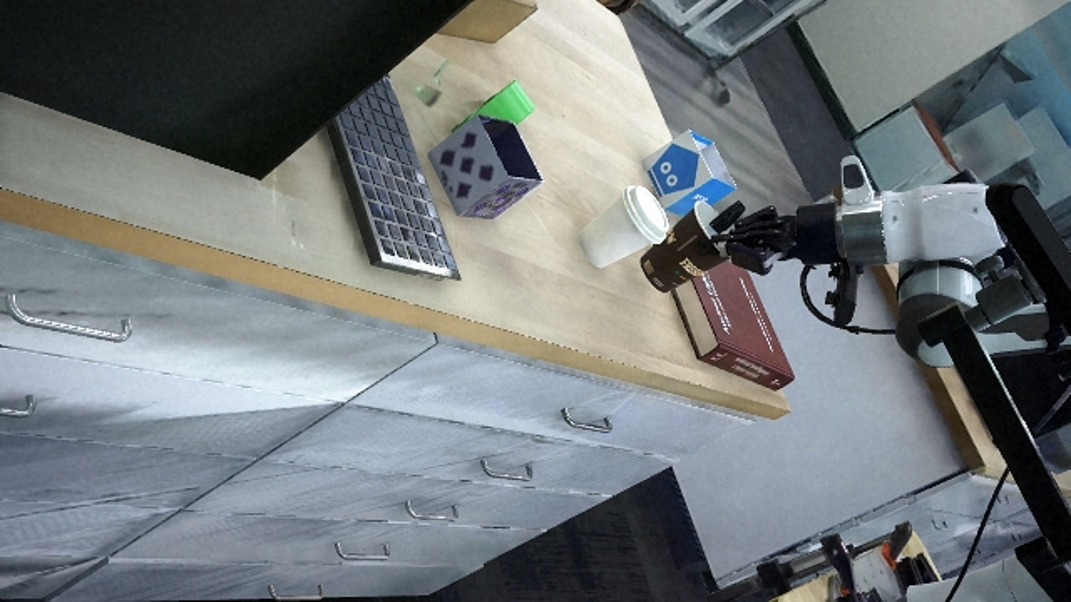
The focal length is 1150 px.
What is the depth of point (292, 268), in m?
0.97
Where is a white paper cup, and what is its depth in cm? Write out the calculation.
Location: (625, 238)
Edges: (597, 216), (623, 257)
Span in the image = sqrt((623 - 597)^2 + (257 - 216)^2) = 49 px
Physical span ≈ 6.1 cm
Depth = focal length * physical span / span in the image = 1150 * 6.1 / 49 = 143.2 cm
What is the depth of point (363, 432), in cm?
132.8
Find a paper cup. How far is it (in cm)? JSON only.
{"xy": [666, 263], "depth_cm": 149.2}
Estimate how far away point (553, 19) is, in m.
1.83
